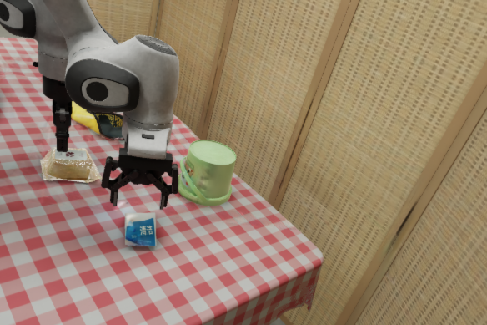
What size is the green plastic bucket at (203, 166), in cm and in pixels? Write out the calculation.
Actual size: about 13.5 cm
Edges: (180, 165), (232, 176)
Size in the image = sqrt((232 - 180)^2 + (176 - 165)^2) = 53 px
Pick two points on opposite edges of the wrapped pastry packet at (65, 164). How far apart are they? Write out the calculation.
Actual size: about 12.9 cm
Edges: (40, 164), (95, 165)
Size in the image = sqrt((95 - 40)^2 + (165 - 164)^2) = 55 px
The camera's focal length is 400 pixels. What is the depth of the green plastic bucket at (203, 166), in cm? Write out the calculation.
Depth = focal length * actual size / size in the image = 400 * 13.5 / 53 = 101.9 cm
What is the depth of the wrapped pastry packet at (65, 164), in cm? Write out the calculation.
Depth = focal length * actual size / size in the image = 400 * 12.9 / 55 = 93.8 cm
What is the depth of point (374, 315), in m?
1.288
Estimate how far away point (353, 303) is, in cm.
139.0
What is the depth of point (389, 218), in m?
1.225
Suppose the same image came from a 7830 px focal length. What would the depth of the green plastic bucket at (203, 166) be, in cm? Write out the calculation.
Depth = focal length * actual size / size in the image = 7830 * 13.5 / 53 = 1994.4 cm
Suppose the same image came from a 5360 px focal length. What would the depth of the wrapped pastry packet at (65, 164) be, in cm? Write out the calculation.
Depth = focal length * actual size / size in the image = 5360 * 12.9 / 55 = 1257.2 cm
